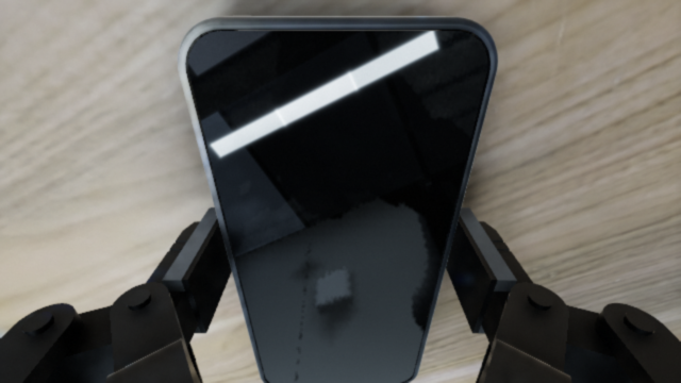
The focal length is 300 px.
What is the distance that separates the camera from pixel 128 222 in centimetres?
12.7

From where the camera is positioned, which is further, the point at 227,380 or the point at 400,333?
the point at 227,380

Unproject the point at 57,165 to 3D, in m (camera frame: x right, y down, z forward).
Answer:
(-0.105, -0.010, 0.113)

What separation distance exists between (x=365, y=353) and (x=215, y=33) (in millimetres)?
138

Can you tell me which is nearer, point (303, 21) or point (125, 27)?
point (303, 21)

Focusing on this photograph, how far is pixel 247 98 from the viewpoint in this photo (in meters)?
0.077

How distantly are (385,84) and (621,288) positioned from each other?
0.168 metres

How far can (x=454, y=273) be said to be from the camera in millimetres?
104

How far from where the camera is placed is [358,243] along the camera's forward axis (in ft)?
0.341

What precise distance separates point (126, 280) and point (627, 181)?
22.1cm

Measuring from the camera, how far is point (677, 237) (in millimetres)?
136

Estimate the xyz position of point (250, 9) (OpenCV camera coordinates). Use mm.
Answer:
(-26, -53, 89)

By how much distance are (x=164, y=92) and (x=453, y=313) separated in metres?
0.163

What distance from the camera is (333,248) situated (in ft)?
0.345

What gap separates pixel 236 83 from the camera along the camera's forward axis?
0.075 metres

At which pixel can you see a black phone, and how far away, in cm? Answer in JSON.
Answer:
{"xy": [381, 154], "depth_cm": 8.6}

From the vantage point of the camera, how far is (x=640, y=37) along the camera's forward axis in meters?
0.094

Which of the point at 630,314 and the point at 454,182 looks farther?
the point at 454,182
